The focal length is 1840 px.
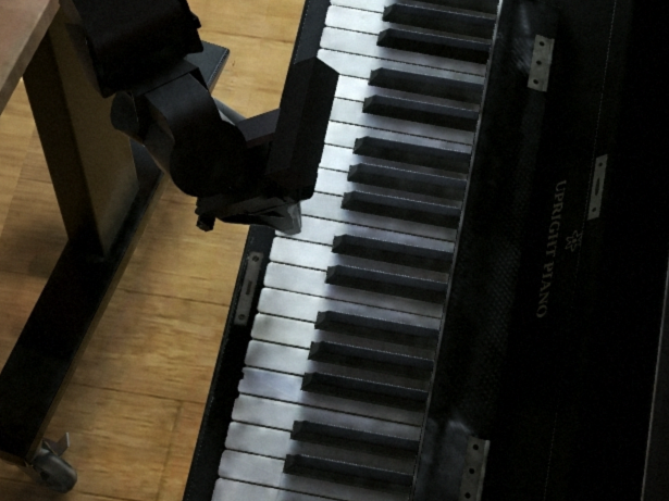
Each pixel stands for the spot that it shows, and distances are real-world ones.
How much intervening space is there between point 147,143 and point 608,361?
1.133 feet

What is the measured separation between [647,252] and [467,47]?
1.209 ft

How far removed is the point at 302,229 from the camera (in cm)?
147.8

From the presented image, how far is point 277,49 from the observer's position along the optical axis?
247.5cm

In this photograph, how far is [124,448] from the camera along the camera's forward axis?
2.20 metres

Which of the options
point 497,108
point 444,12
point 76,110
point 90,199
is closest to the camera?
point 497,108

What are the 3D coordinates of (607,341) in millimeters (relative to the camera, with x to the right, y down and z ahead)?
(177, 59, 1190)

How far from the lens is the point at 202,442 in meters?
1.41

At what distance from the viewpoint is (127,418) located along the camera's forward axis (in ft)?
7.27

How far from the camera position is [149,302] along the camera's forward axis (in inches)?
90.23

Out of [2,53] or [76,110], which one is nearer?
[2,53]

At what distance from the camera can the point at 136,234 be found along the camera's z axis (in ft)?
7.19

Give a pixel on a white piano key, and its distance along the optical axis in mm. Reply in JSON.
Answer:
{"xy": [324, 210], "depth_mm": 1487}

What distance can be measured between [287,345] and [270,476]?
111 millimetres

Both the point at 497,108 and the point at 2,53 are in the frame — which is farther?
the point at 2,53

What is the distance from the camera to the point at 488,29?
1.57 m

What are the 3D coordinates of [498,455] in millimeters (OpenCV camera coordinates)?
(112, 140, 1256)

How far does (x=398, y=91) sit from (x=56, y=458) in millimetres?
779
